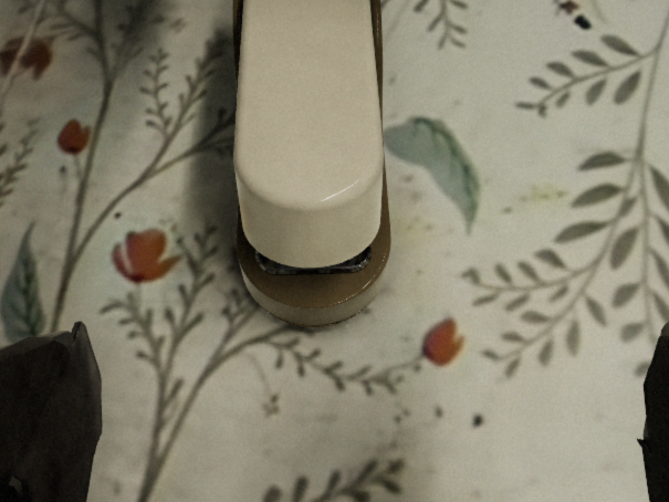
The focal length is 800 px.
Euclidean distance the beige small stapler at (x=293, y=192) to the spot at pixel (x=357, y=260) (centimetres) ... 3.1
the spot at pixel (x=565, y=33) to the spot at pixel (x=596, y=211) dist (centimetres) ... 4.5
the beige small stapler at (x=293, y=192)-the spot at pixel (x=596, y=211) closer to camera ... beige small stapler at (x=293, y=192)
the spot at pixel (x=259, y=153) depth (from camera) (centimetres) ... 11.2
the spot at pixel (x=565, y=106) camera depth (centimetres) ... 16.5
